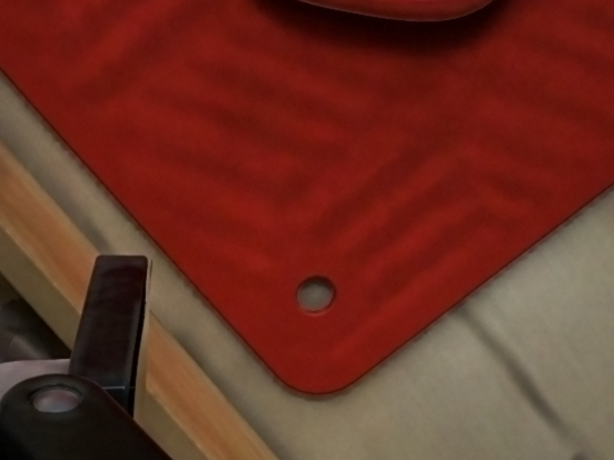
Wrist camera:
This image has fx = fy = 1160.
Point (93, 383) and point (523, 15) differ in depth, and the closer of them is point (93, 383).
The distance from the camera to point (127, 352) is 128 millimetres.
The photo places point (240, 70) at a depth of 263 millimetres.
The photo places point (237, 309) at a depth of 279 millimetres.
